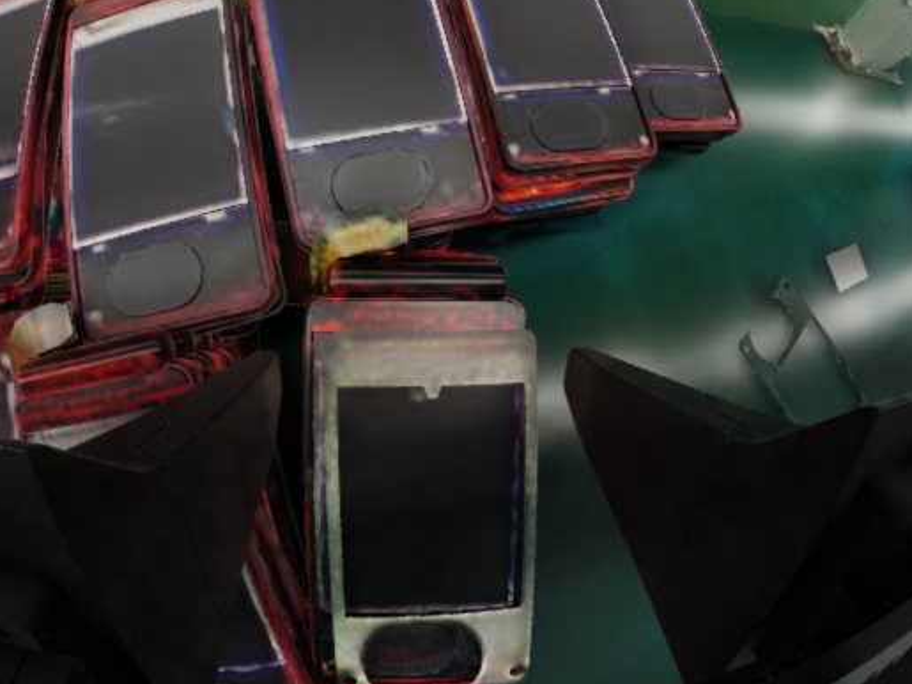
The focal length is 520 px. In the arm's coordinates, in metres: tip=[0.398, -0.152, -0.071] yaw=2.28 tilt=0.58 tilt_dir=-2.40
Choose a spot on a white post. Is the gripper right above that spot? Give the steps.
White post: pixel (911, 13)
Where the gripper would land: (423, 377)
Gap right in the picture ≈ 0.319 m
Gap up in the picture ≈ 0.197 m
Picture right, in the arm's axes = (cos(yaw), sin(yaw)) = (cos(2.28), sin(2.28)) = (-0.651, 0.759)
Picture up, in the arm's axes = (-sin(yaw), cos(yaw)) = (-0.759, -0.651)
Move = gap right × picture right + gap up × picture up = 0.319 × (-0.651, 0.759) + 0.197 × (-0.759, -0.651) = (-0.357, 0.114) m
New position = tip + move = (0.398, -0.152) + (-0.357, 0.114) = (0.041, -0.038) m
Distance to move = √((-0.357)² + 0.114²) = 0.375 m
Lined up (within 0.02 m)? 0.375 ≥ 0.02, so no
